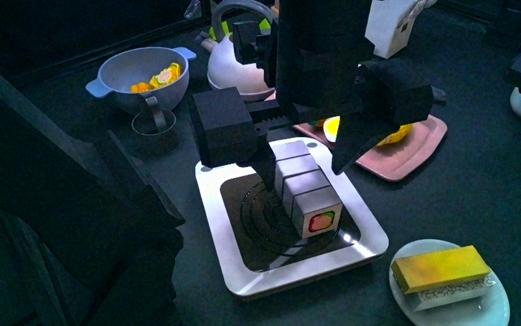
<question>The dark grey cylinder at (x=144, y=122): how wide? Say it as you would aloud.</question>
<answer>five centimetres</answer>
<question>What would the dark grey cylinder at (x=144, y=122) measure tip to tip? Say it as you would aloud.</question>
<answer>eight centimetres</answer>
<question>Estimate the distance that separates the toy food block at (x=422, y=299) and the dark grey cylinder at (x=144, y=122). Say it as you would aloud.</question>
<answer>thirty-seven centimetres</answer>
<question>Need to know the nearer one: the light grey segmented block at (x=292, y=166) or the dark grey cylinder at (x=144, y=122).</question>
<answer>the light grey segmented block</answer>
